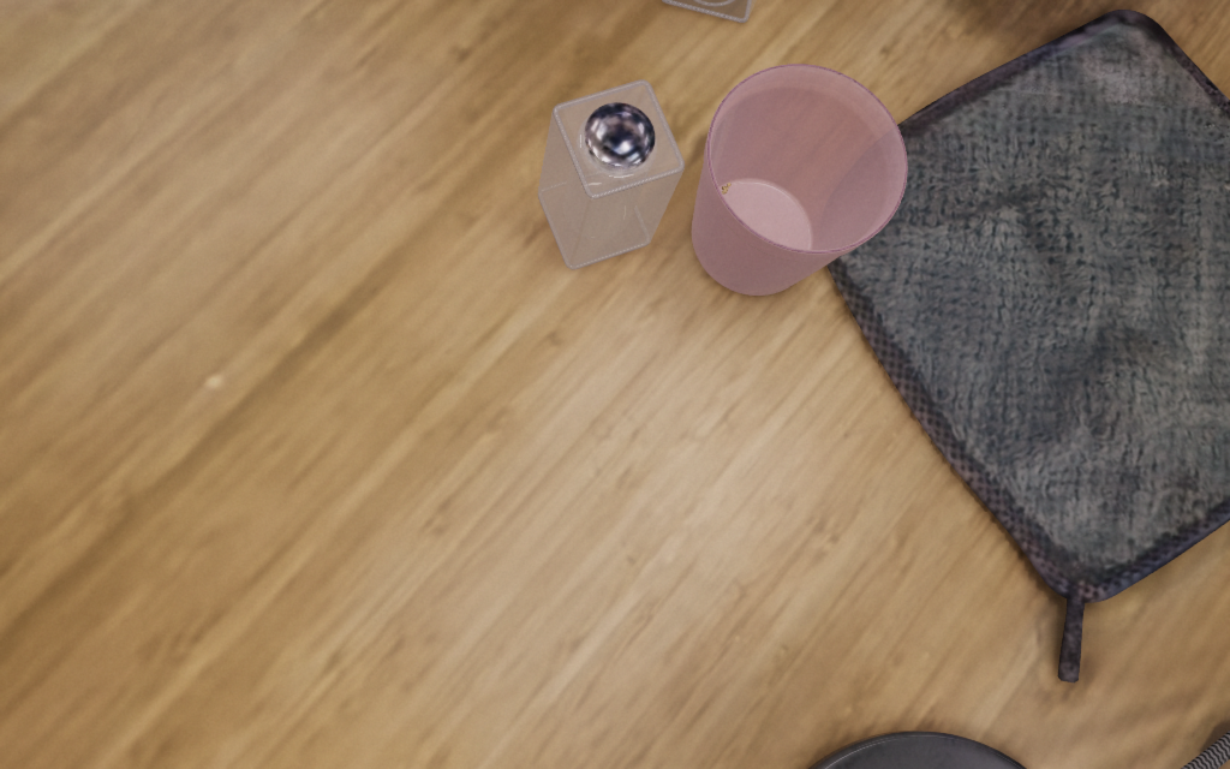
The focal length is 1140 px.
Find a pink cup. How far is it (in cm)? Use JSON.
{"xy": [816, 143], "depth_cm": 46.6}
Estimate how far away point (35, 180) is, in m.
0.458
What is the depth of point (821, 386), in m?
0.483
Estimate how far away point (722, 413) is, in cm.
47.4
